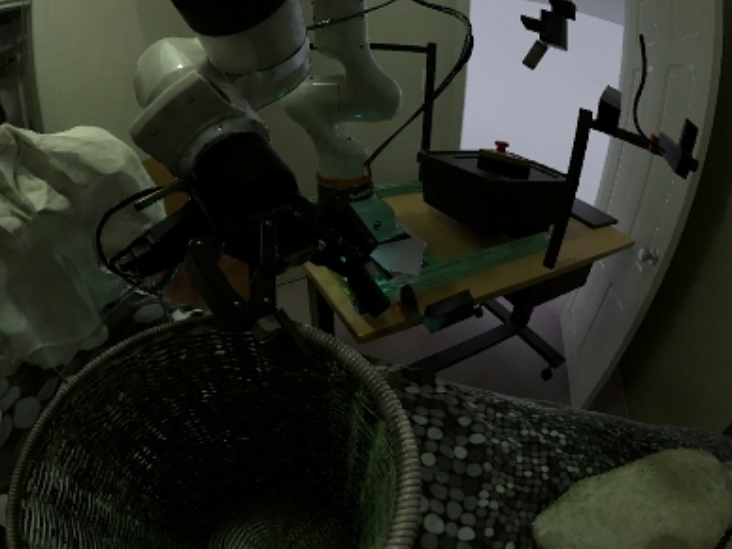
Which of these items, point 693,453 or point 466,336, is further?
point 466,336

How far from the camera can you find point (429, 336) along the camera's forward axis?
1788 millimetres

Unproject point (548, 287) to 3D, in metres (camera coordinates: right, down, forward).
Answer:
(0.628, 0.033, 1.086)

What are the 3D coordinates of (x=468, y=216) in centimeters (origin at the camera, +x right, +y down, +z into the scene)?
(27.4, -15.9, 89.3)

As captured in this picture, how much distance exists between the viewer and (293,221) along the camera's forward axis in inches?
9.65

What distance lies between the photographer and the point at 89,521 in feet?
0.540

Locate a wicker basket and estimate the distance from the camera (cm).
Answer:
(321, 517), 33.9 cm

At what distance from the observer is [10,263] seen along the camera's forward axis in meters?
0.236

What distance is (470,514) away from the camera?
0.345 metres

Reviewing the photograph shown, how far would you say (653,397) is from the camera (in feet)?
3.475

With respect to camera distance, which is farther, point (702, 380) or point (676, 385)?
point (676, 385)

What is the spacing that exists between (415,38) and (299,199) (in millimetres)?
1681

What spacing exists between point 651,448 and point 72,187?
0.921 m

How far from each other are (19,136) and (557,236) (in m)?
1.039

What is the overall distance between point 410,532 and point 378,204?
74.3 centimetres

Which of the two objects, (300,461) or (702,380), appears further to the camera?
(702,380)

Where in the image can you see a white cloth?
(2, 244)

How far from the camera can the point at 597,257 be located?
945 millimetres

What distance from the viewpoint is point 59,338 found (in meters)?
0.313
